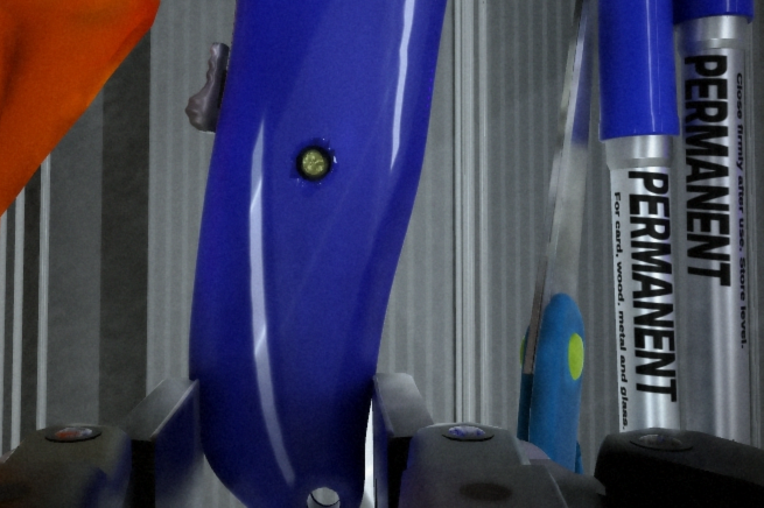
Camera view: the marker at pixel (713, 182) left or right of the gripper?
right
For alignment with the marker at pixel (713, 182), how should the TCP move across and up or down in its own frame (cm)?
right: 9.2 cm, then up: 4.4 cm
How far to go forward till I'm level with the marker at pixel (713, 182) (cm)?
roughly 4.5 cm
